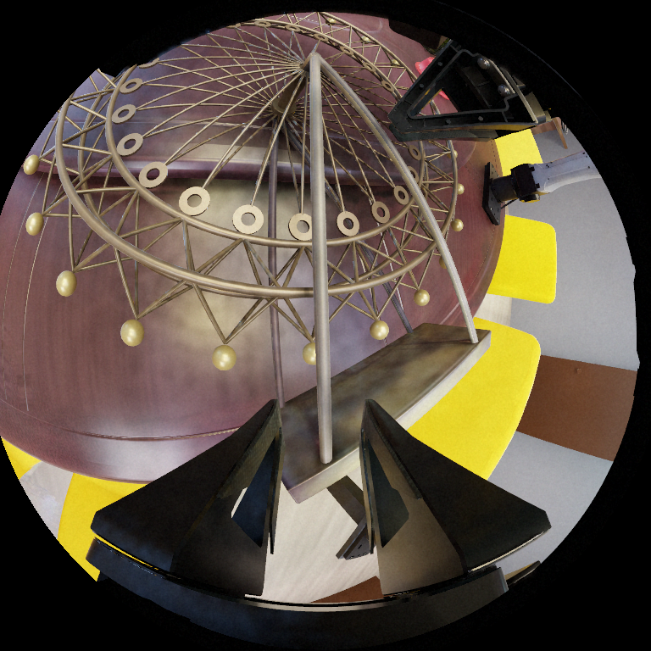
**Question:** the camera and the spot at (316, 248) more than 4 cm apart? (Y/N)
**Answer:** Y

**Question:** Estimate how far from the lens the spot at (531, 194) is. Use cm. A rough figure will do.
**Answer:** 33

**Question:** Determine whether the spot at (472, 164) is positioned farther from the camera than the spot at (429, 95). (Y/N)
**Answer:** Y

